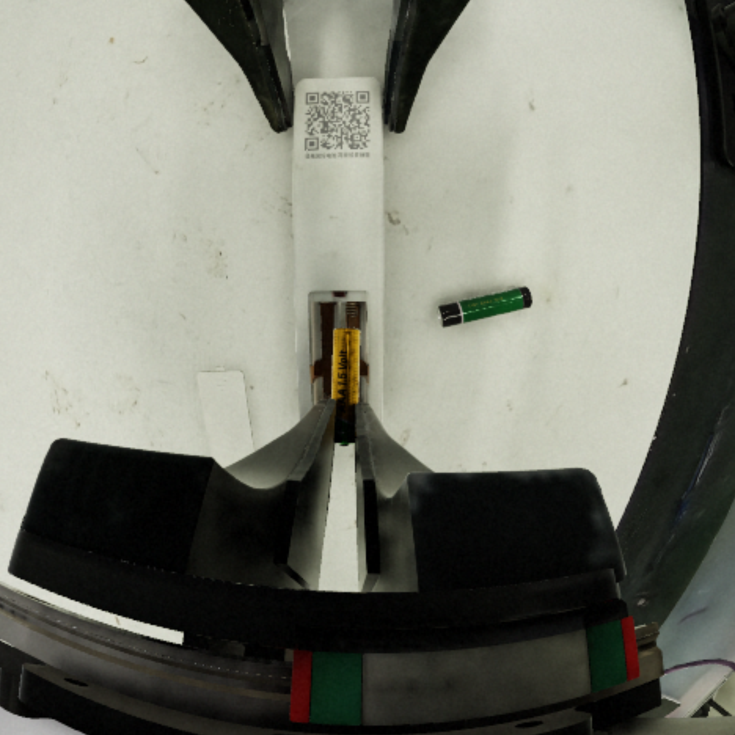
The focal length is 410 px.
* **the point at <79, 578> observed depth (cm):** 2.6
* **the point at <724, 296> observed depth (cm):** 18.1
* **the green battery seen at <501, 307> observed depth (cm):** 16.9
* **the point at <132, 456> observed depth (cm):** 3.5
